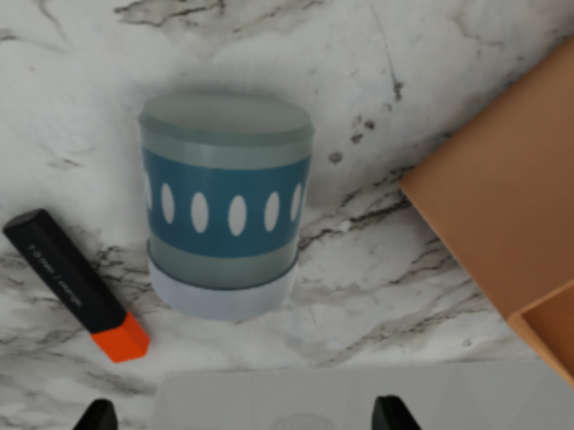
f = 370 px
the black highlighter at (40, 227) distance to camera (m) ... 0.17
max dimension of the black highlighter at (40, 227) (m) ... 0.08
